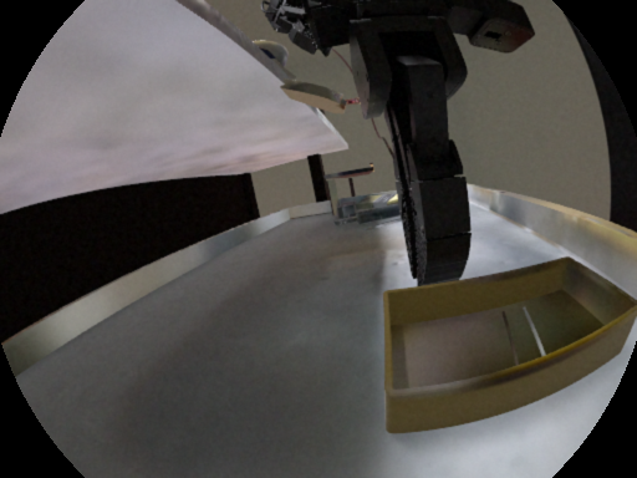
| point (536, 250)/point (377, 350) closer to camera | point (377, 350) |
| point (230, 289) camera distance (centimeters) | 22.2 |
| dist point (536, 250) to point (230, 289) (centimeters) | 30.6 |
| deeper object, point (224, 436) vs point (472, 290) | point (472, 290) |
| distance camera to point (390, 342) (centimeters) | 7.2 |
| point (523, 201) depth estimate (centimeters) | 20.1 |
